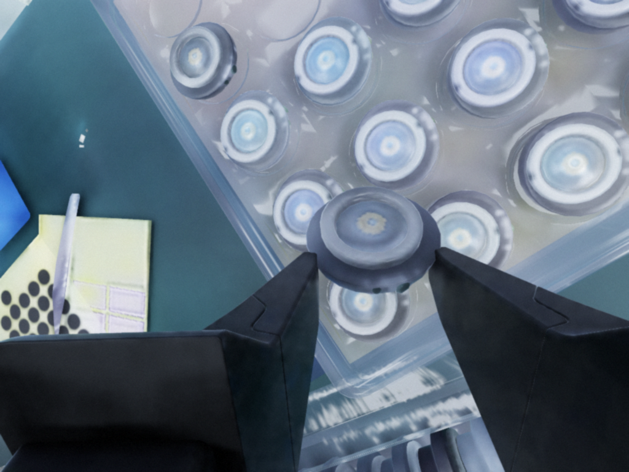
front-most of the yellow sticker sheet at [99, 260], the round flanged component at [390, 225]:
round flanged component
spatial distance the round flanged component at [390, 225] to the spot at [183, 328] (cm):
18.9
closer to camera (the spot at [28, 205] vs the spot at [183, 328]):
spot at [183, 328]
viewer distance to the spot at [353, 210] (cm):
11.6
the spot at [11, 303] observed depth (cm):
29.6
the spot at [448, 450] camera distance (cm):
16.9
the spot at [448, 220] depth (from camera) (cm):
15.7
